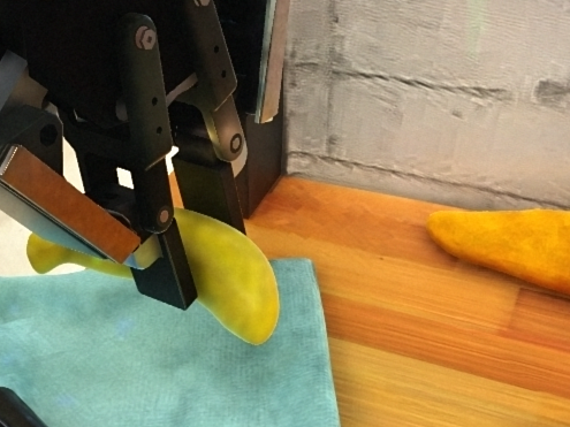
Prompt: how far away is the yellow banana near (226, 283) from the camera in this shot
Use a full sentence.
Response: The yellow banana near (226, 283) has a depth from the camera of 0.278 meters.

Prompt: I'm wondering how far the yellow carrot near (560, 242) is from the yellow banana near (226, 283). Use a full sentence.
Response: The straight-line distance between the yellow banana near (226, 283) and the yellow carrot near (560, 242) is 0.163 meters.

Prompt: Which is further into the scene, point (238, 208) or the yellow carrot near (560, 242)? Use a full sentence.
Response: Comparing point (238, 208) with the yellow carrot near (560, 242), the object at greater depth is the yellow carrot near (560, 242).

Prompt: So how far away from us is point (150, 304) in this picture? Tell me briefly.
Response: The depth of point (150, 304) is 0.370 meters.

